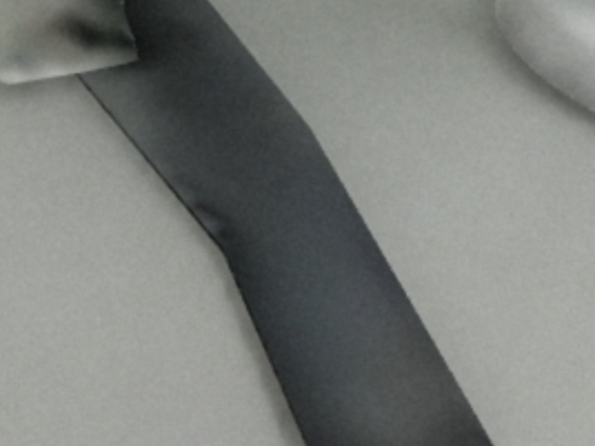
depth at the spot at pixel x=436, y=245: 11 centimeters.
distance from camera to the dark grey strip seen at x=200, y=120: 11 centimeters.
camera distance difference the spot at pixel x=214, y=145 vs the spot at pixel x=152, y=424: 3 centimeters.
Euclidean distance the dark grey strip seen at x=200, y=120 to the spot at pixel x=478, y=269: 5 centimeters.
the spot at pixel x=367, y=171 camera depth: 12 centimeters.
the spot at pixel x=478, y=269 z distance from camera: 11 centimeters.
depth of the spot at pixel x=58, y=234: 10 centimeters.
